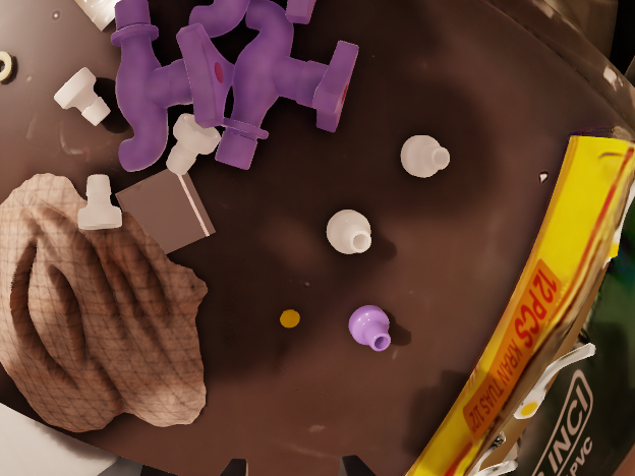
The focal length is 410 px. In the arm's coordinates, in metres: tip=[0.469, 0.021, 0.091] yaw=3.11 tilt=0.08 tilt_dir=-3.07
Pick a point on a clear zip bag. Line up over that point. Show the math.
Clear zip bag: at (161, 207)
Spot straight below the gripper: (260, 283)
Gap right in the picture: about -0.055 m
Gap up in the picture: about 0.046 m
Picture right, in the arm's axes = (cos(yaw), sin(yaw)) = (cos(3.11), sin(3.11)) = (-1.000, 0.032)
Picture up, in the arm's axes = (-sin(yaw), cos(yaw)) = (-0.032, -1.000)
Move = gap right * picture right + gap up * picture up = -0.055 * (-1.000, 0.032) + 0.046 * (-0.032, -1.000) = (0.054, -0.048) m
Target = tip + move = (0.469, 0.021) + (0.054, -0.048) = (0.523, -0.027) m
Distance to move = sqrt(0.054^2 + (-0.048)^2) = 0.072 m
Lined up before the move (within 0.02 m)? 0.072 >= 0.02, so no
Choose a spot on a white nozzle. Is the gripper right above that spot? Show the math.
White nozzle: at (94, 211)
Spot straight below the gripper: (260, 283)
Gap right in the picture: about -0.089 m
Gap up in the picture: about 0.048 m
Picture right, in the arm's axes = (cos(yaw), sin(yaw)) = (cos(3.11), sin(3.11)) = (-1.000, 0.032)
Picture up, in the arm's axes = (-sin(yaw), cos(yaw)) = (-0.032, -1.000)
Move = gap right * picture right + gap up * picture up = -0.089 * (-1.000, 0.032) + 0.048 * (-0.032, -1.000) = (0.087, -0.051) m
Target = tip + move = (0.469, 0.021) + (0.087, -0.051) = (0.556, -0.030) m
Distance to move = sqrt(0.087^2 + (-0.051)^2) = 0.101 m
Lined up (within 0.02 m)? 0.101 >= 0.02, so no
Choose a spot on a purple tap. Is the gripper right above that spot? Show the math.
Purple tap: at (205, 90)
Spot straight below the gripper: (260, 283)
Gap right in the picture: about -0.027 m
Gap up in the picture: about 0.106 m
Picture right, in the arm's axes = (cos(yaw), sin(yaw)) = (cos(3.11), sin(3.11)) = (-1.000, 0.032)
Picture up, in the arm's axes = (-sin(yaw), cos(yaw)) = (-0.032, -1.000)
Move = gap right * picture right + gap up * picture up = -0.027 * (-1.000, 0.032) + 0.106 * (-0.032, -1.000) = (0.024, -0.107) m
Target = tip + move = (0.469, 0.021) + (0.024, -0.107) = (0.493, -0.086) m
Distance to move = sqrt(0.024^2 + (-0.107)^2) = 0.110 m
Lined up (within 0.02 m)? 0.110 >= 0.02, so no
